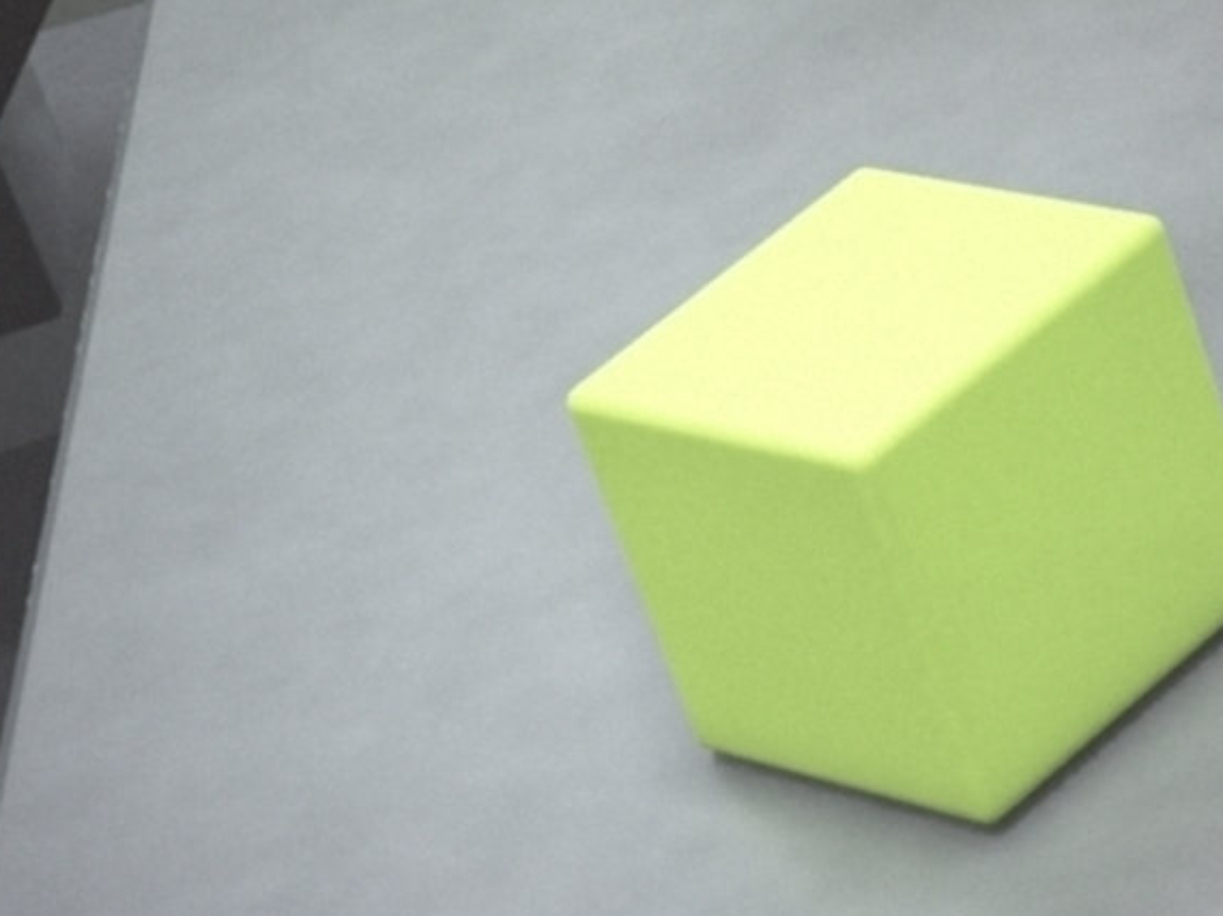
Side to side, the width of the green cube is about 1.6 in.
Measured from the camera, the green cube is 16.6 in away.
